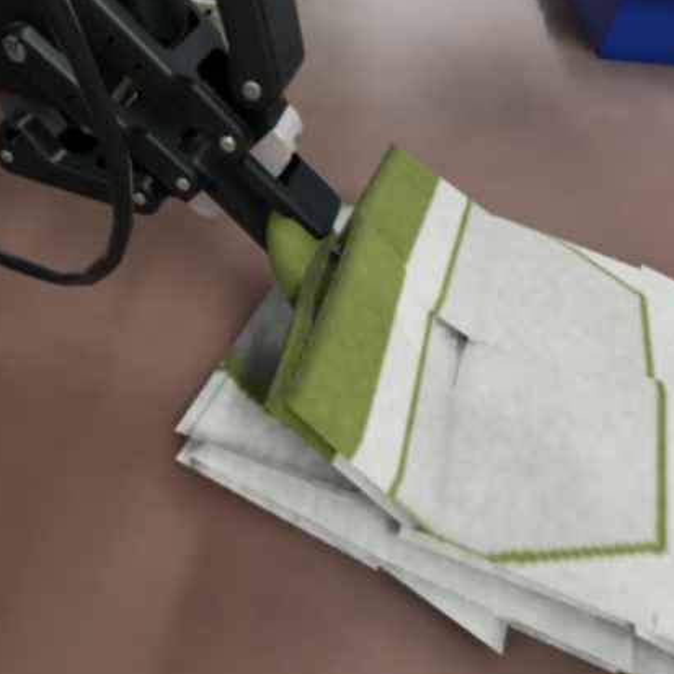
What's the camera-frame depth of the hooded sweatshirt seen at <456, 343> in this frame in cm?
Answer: 21.3 centimetres.
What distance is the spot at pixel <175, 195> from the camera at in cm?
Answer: 18.1 centimetres.
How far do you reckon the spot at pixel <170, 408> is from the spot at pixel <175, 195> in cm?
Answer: 9.0 centimetres.
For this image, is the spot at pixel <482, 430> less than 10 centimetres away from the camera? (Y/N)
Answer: N.
